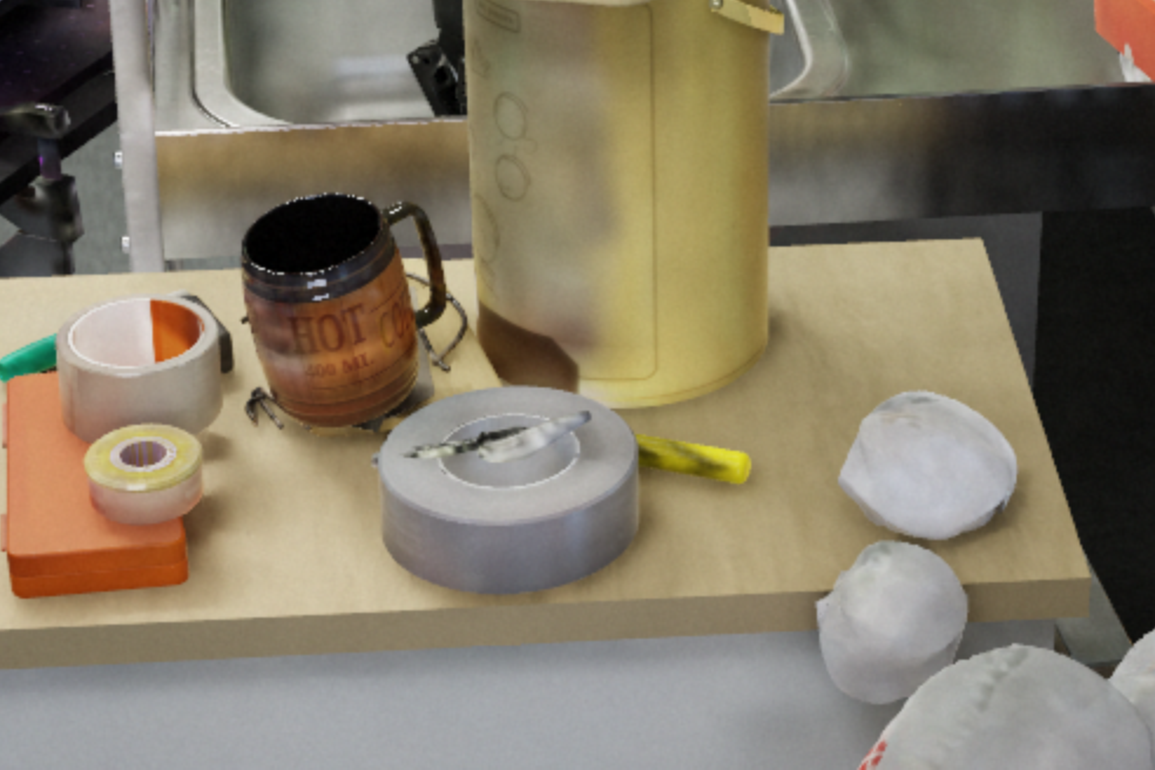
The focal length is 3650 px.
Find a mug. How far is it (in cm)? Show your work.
Location: (334, 322)
Opposite edges: (321, 195), (376, 417)
Size in the image = √((376 - 321)² + (417 - 195)²) = 229 px
Actual size ≈ 13.3 cm
Depth = focal length × actual size / size in the image = 3650 × 13.3 / 229 = 212.0 cm
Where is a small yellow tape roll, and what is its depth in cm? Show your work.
Location: (167, 468)
Opposite edges: (87, 475), (201, 475)
Size in the image = 201 - 87 = 114 px
Actual size ≈ 6.1 cm
Depth = focal length × actual size / size in the image = 3650 × 6.1 / 114 = 195.3 cm
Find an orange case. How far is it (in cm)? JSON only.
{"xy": [43, 529], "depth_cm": 198.2}
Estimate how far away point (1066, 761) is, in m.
1.78
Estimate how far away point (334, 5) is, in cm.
281.6
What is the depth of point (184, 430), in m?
2.06
